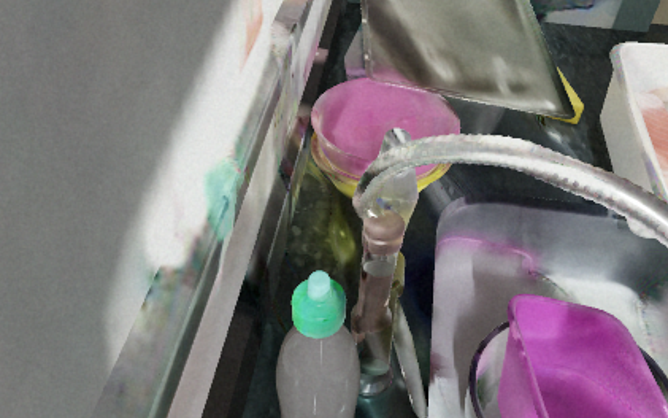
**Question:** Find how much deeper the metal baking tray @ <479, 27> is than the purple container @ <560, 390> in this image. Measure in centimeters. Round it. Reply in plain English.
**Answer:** Depth difference is 16cm.

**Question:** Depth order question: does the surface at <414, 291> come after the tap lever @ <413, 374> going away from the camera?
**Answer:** Yes.

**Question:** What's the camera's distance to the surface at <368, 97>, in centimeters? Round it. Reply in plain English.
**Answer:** It's 75cm away.

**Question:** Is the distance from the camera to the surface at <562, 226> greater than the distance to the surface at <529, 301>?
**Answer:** Yes.

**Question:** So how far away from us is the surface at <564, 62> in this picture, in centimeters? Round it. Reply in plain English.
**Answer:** Roughly 104cm.

